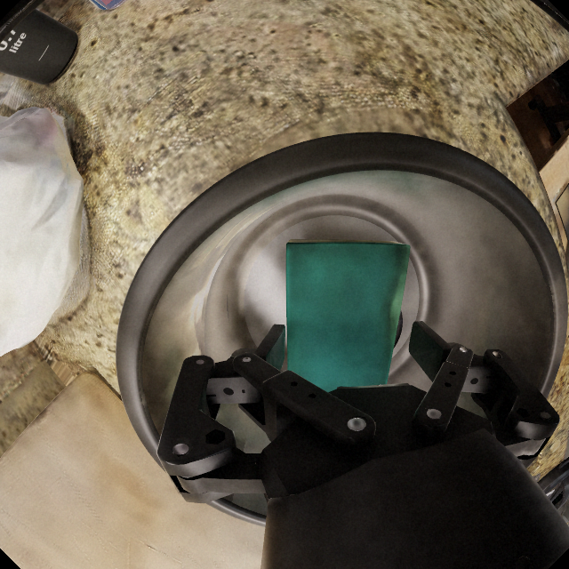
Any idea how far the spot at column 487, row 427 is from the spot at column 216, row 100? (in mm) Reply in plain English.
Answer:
That's roughly 254 mm.
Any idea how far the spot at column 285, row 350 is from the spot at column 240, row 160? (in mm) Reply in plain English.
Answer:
That's roughly 159 mm.
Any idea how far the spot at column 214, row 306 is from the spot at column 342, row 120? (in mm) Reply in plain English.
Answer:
That's roughly 167 mm.
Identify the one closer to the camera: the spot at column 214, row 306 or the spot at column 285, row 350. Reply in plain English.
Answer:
That would be the spot at column 214, row 306.
